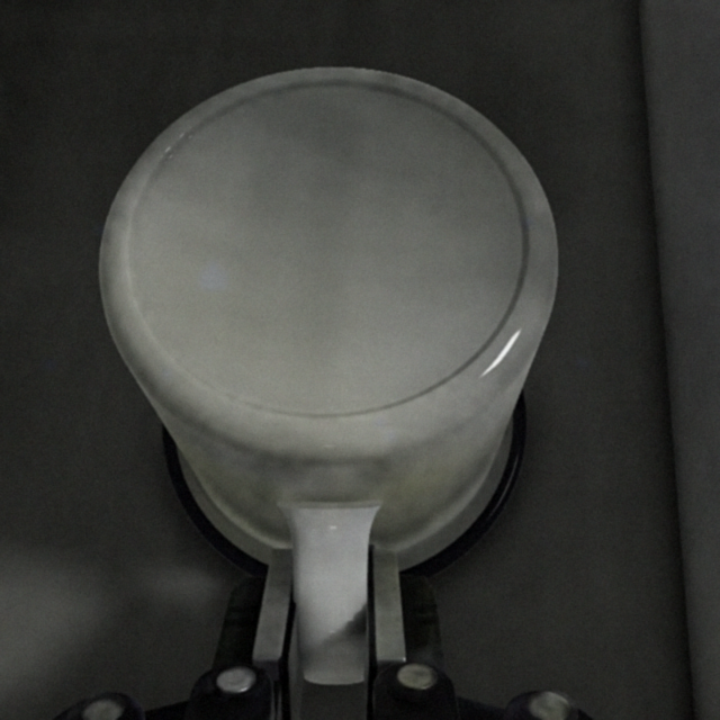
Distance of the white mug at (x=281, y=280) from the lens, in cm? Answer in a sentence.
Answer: In camera coordinates, the white mug at (x=281, y=280) has a depth of 14 cm.
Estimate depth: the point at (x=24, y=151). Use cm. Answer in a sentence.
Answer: From the lens, the point at (x=24, y=151) is about 27 cm away.
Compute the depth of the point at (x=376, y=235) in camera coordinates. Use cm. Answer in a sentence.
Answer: Measured from the camera, the point at (x=376, y=235) is 14 cm away.
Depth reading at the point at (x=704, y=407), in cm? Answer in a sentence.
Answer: Looking through the camera, the point at (x=704, y=407) is about 20 cm away.
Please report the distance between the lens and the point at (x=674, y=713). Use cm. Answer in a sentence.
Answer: The depth of the point at (x=674, y=713) is 19 cm.
